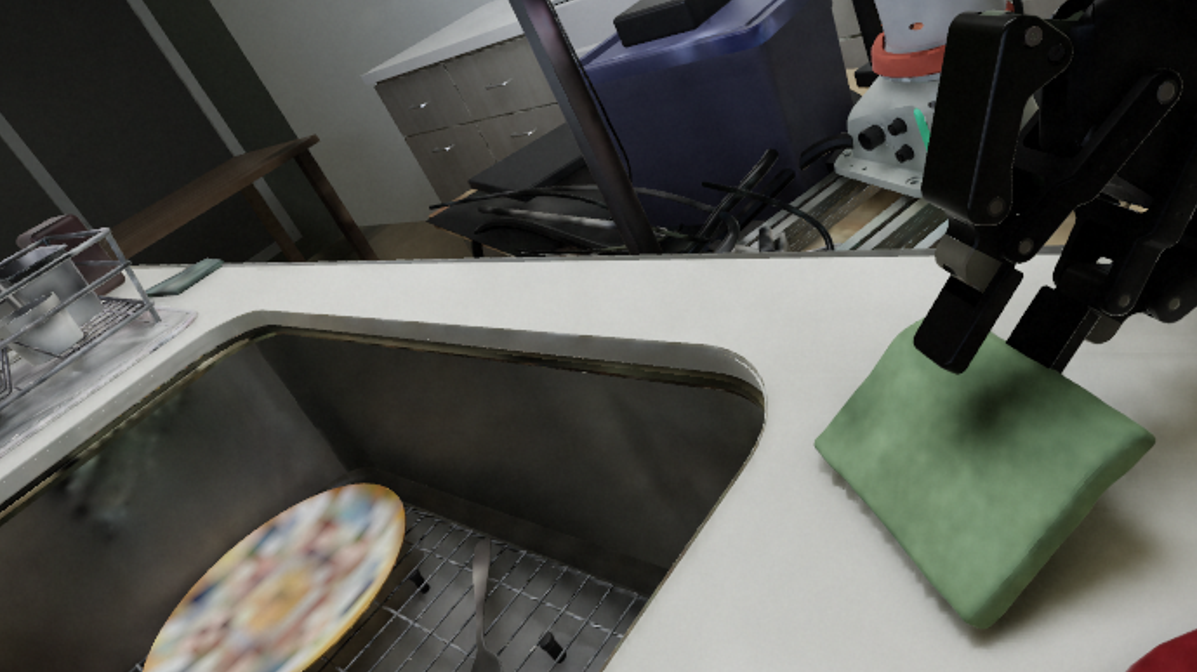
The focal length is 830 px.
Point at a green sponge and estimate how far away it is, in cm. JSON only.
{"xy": [980, 495], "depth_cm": 26.2}
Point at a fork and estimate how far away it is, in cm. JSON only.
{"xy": [487, 667], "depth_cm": 61.5}
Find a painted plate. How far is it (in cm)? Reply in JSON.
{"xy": [325, 577], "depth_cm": 79.9}
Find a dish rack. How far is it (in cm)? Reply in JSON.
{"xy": [98, 235], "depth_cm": 95.7}
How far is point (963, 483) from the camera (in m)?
0.269
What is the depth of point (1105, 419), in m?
0.242
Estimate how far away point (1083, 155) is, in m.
0.242
